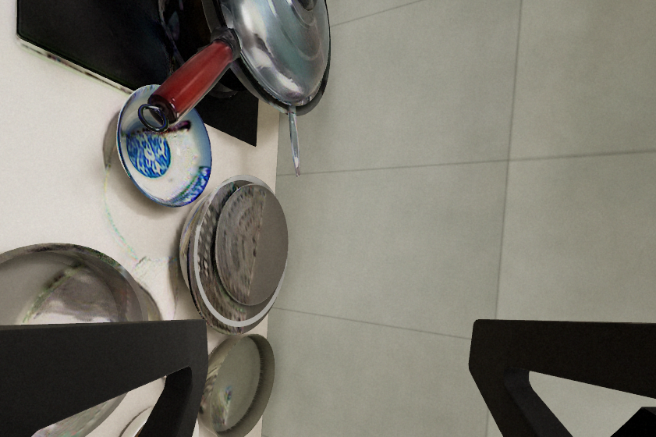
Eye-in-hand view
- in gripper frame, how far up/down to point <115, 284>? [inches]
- down by 3.4 inches
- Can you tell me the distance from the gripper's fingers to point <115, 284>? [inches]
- around 16.8 inches
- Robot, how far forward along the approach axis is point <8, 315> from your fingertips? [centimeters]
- around 26.5 centimeters
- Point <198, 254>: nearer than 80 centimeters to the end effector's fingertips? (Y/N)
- Y
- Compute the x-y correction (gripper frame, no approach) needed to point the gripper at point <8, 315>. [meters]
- left by 0.312 meters, down by 0.097 meters
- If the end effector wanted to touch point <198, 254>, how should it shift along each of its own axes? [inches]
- left by 5.9 inches, down by 2.5 inches, forward by 16.5 inches
